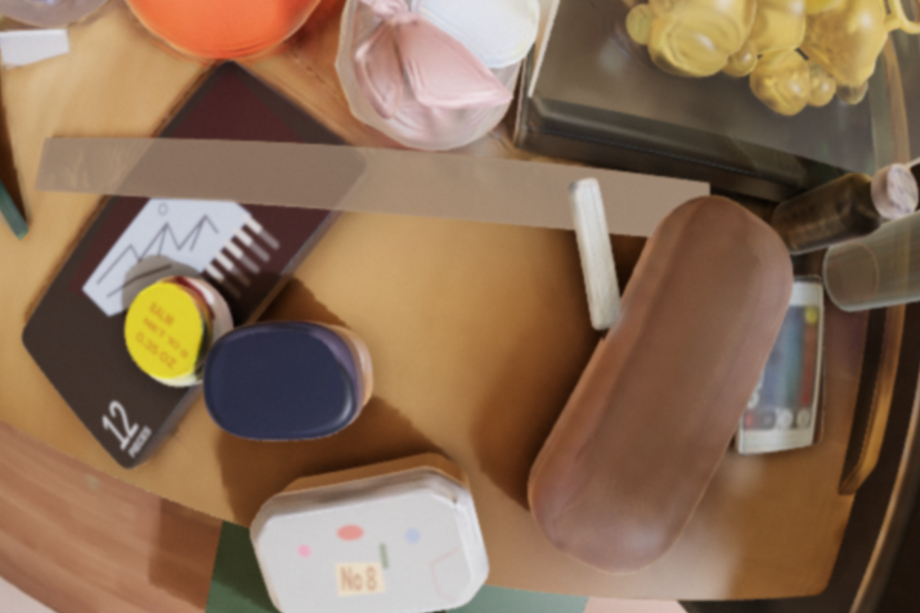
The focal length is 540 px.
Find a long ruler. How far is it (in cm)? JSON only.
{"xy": [282, 169], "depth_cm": 23.6}
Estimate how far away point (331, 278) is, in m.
0.243
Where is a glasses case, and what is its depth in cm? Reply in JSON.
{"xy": [632, 416], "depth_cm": 18.1}
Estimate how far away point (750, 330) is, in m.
0.181
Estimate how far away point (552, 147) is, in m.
0.233
